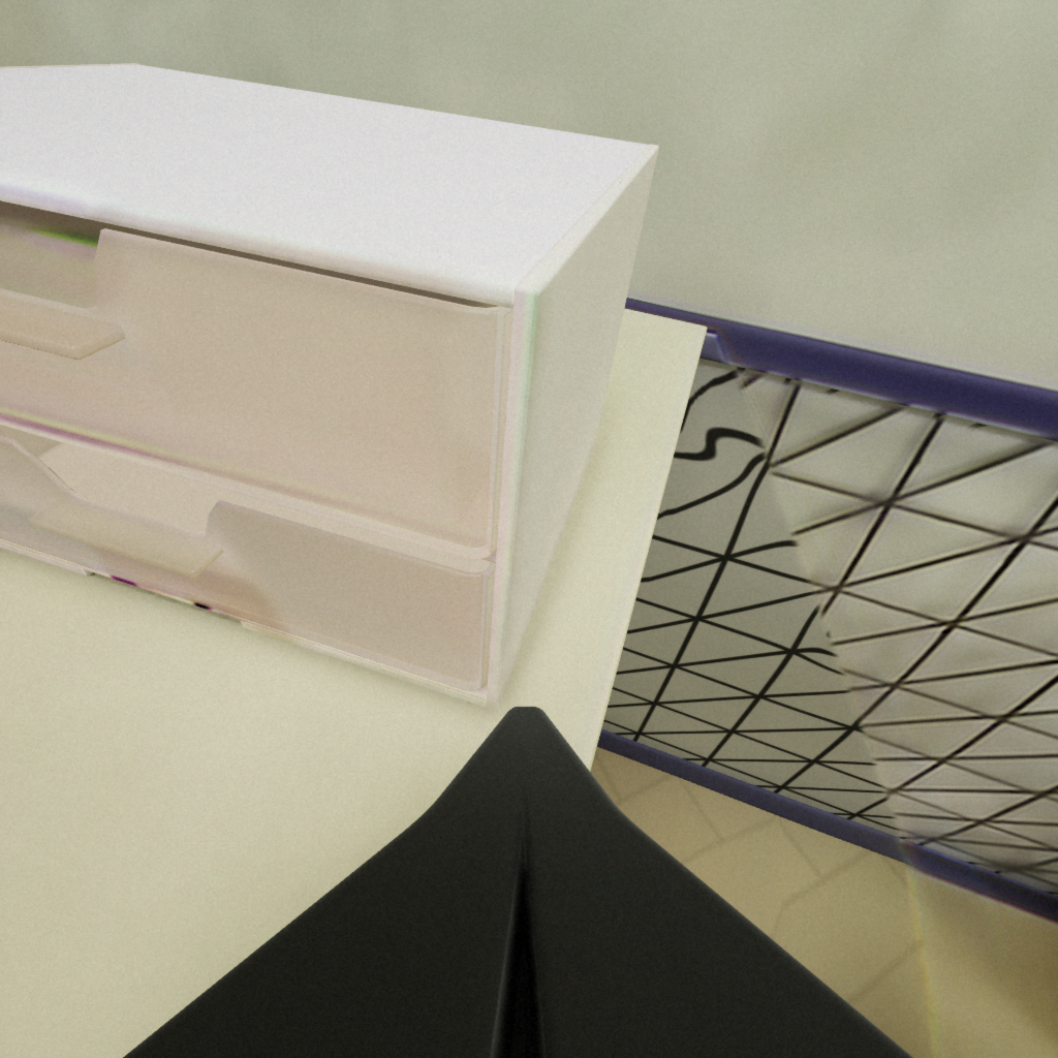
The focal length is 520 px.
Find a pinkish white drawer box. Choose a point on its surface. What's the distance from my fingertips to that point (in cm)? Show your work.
Where the fingertips would meet: at (526, 747), depth ≈ 7.4 cm
Pinkish white drawer box: at (401, 453), depth ≈ 10.6 cm
Forward = object depth − fingertip depth = 10.6 − 7.4 = 3.2 cm
Right of the fingertips ≈ -2.5 cm
Down from the fingertips ≈ -4.6 cm
Straight-line distance = √(forward² + right² + down²) = √(3.2² + (-2.5)² + (-4.6)²) = 6.1 cm
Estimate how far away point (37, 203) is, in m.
0.092
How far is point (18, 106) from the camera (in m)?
0.137
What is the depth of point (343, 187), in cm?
10.9
